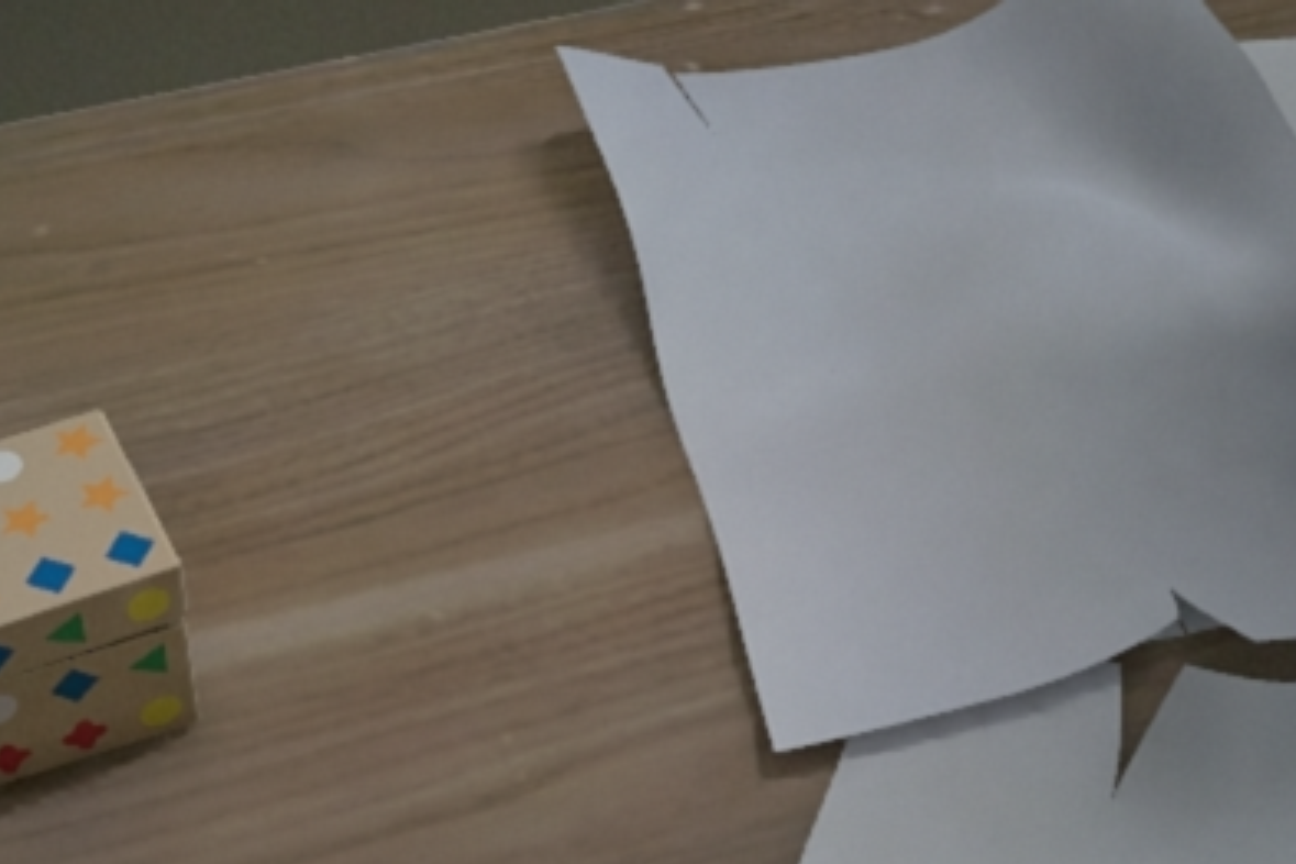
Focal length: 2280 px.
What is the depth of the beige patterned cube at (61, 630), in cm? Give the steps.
True span: about 7.6 cm
Edges: (0, 441), (100, 751)
Span in the image = sqrt((100 - 0)^2 + (751 - 441)^2) = 326 px
Depth = focal length * true span / span in the image = 2280 * 7.6 / 326 = 53.2 cm
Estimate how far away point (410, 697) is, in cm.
54.7
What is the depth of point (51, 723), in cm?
52.1
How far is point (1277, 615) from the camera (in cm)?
53.8
